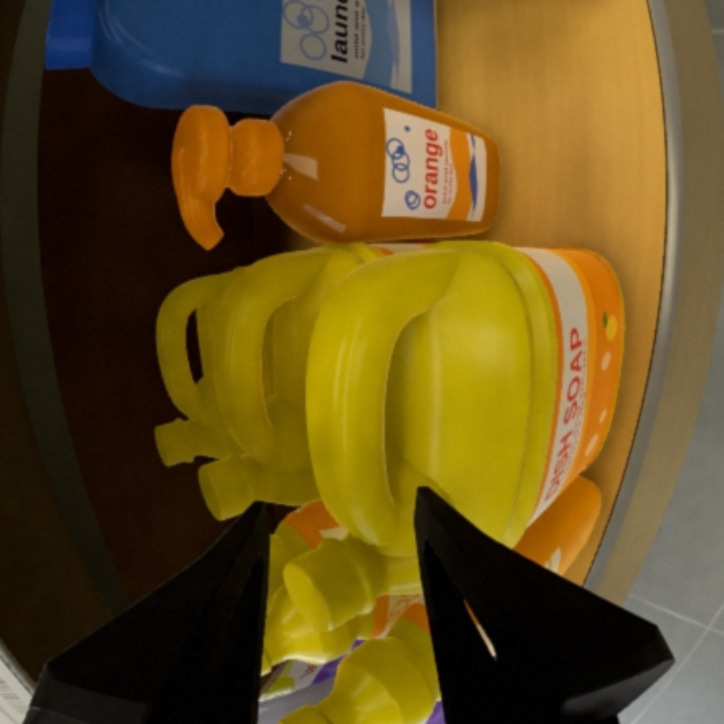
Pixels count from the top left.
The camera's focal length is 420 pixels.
> For this image, determine the depth of the yellow dish soap jug at pixel (424, 332).
A: 19.4 in
B: 36.7 in
C: 5.4 in
D: 10.2 in
C
> how far away is the orange pump soap bottle at pixel (356, 144) from the camera in this shot
A: 34.2 in
B: 20.2 in
C: 7.1 in
D: 12.0 in
C
> The surface at (215, 574): less than 6 in from camera?
A: Yes
B: No
A
> I wonder if the surface at (585, 601) is further away from the camera than the surface at (650, 79).
A: Yes
B: No
B
> For the surface at (21, 621) and the surface at (272, 105), which is farther from the camera?
A: the surface at (21, 621)
B: the surface at (272, 105)
B
